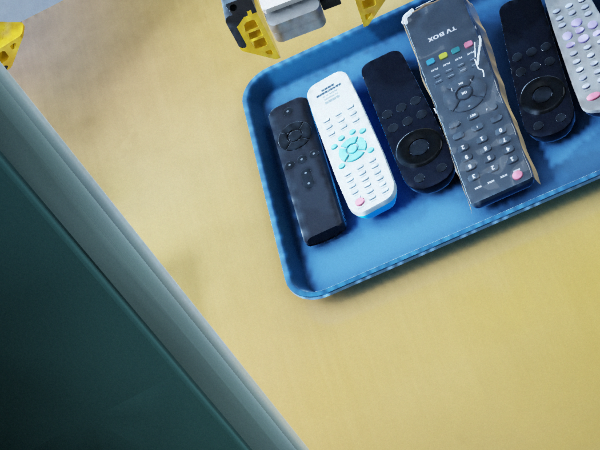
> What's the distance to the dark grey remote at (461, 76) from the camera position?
~1.57 m
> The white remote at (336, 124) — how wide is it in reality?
~0.04 m
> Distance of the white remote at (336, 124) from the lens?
~1.60 m
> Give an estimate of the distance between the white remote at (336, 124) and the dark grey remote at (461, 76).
~0.11 m
